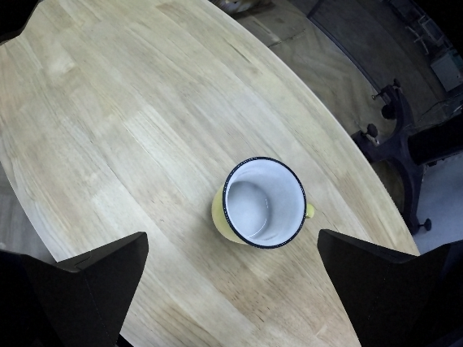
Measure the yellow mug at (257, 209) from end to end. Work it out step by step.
True size ≈ 10.4 cm
Opposite edges: (231, 240), (292, 170)
Apparent size = √((292 − 231)² + (240 − 170)²) = 93 px
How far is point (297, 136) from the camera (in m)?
0.366
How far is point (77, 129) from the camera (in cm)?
27.4
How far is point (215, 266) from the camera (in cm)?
29.1
